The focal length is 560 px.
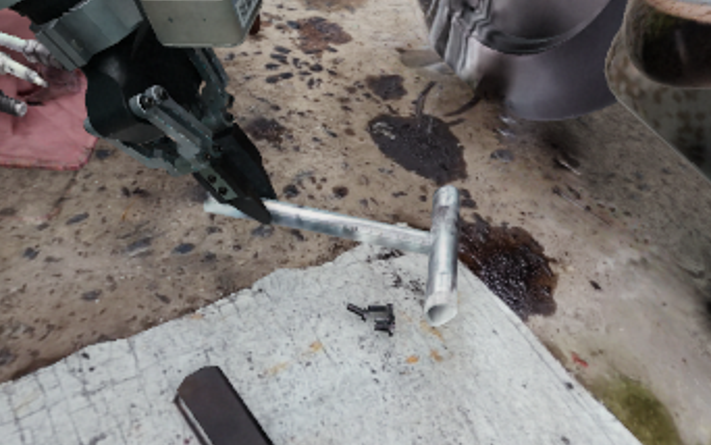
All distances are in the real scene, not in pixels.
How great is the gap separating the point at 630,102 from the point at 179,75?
31.4 centimetres

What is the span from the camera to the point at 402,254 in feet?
1.58

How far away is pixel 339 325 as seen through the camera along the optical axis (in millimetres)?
421

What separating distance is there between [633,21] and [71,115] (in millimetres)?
458

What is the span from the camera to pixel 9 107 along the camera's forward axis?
20.09 inches

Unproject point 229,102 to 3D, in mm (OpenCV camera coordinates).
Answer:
(-71, -68, 363)

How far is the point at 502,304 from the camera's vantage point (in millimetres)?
456

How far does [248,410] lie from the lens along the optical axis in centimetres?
35.4

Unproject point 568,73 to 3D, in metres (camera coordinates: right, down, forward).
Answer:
(0.221, -0.145, 0.566)

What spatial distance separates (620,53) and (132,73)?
32.8 centimetres

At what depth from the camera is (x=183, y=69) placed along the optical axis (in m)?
0.33

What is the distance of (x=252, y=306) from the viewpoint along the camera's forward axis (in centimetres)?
42.4

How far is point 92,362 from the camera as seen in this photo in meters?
0.38

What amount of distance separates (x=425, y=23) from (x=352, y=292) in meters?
0.43

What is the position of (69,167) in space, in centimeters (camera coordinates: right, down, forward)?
(-22.6, -3.9, 49.6)

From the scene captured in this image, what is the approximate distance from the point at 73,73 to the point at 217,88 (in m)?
0.29

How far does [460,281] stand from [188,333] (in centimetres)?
21.9

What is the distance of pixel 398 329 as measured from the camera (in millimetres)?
425
